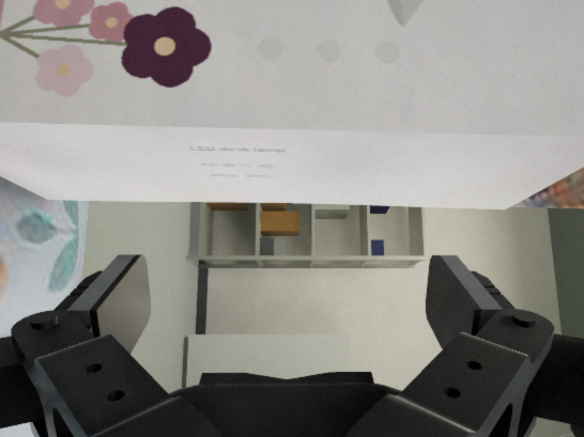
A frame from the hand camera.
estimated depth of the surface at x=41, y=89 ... 0.130 m
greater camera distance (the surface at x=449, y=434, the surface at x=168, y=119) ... the surface at x=168, y=119
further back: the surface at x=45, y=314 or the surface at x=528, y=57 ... the surface at x=528, y=57
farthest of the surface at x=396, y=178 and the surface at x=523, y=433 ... the surface at x=396, y=178
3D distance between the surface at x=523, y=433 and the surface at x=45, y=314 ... 0.102 m
